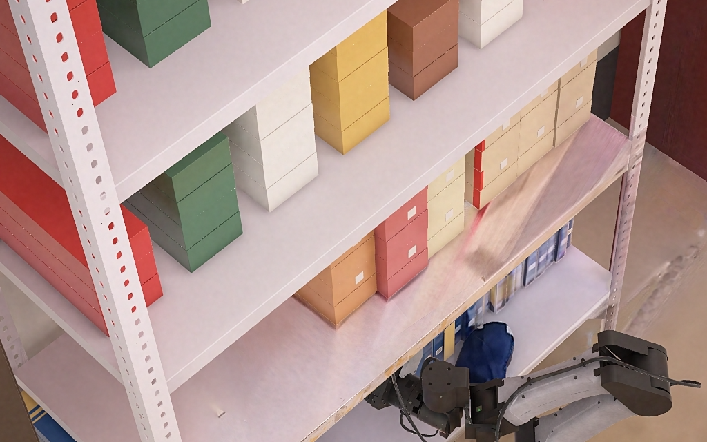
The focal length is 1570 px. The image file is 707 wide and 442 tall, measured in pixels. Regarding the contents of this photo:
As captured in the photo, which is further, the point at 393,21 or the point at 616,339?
the point at 616,339

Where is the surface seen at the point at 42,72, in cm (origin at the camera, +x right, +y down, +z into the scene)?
(-28.4, -13.5, 142.9)

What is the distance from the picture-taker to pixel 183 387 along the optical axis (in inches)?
91.20

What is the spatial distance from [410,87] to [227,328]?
44.2 cm

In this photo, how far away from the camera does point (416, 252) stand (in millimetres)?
2384

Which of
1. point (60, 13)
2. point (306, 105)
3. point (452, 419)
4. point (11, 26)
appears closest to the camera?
point (60, 13)

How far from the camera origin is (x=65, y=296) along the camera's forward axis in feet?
6.43

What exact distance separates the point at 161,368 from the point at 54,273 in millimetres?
197

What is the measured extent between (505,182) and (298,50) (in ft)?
2.88

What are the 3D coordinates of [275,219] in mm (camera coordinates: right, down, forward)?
(-101, -2, 2030)

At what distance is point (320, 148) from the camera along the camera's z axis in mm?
2103

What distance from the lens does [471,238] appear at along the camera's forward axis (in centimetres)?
246.8

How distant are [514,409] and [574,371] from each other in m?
0.12

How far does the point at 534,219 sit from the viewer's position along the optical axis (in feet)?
8.16

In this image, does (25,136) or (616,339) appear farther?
(616,339)

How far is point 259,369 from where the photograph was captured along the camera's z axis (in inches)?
91.74

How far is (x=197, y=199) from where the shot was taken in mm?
1897

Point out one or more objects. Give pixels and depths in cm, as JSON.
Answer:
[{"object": "shelf post", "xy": [83, 171], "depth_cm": 153.5}]
